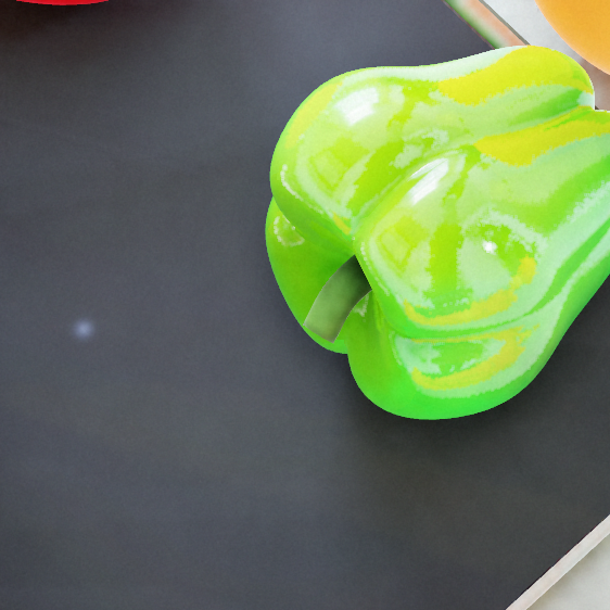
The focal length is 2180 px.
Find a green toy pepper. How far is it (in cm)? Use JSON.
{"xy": [528, 199], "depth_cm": 41.0}
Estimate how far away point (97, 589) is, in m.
0.450
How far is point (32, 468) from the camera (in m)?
0.459
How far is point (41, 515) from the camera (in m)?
0.455
